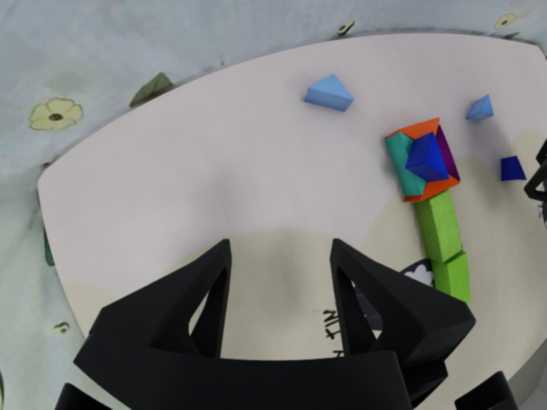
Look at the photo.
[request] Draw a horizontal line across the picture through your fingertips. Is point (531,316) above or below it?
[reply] Below.
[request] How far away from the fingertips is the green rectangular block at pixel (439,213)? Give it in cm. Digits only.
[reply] 14.9
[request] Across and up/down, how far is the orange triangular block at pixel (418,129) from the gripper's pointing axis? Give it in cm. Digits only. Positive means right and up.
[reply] 12.0, 5.1
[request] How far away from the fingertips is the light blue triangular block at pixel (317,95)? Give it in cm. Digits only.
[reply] 13.1
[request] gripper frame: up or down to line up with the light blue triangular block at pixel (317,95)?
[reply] up
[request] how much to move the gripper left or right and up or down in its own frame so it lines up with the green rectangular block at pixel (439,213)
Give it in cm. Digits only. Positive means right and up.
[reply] 13.9, -1.2
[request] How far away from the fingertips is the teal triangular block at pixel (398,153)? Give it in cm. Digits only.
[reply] 13.9
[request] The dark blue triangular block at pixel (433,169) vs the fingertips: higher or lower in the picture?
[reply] Higher.
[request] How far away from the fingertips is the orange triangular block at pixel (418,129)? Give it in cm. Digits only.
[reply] 15.7
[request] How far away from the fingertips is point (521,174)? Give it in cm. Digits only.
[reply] 30.4
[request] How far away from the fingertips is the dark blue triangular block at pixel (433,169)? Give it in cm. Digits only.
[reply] 12.2
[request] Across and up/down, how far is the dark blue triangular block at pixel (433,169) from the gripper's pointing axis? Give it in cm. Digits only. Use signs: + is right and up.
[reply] 11.0, 3.0
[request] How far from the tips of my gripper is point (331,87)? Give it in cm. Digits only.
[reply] 13.4
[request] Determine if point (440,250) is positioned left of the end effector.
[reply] No.
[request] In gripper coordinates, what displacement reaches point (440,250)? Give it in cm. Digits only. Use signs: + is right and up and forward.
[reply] 14.3, -4.1, 3.7
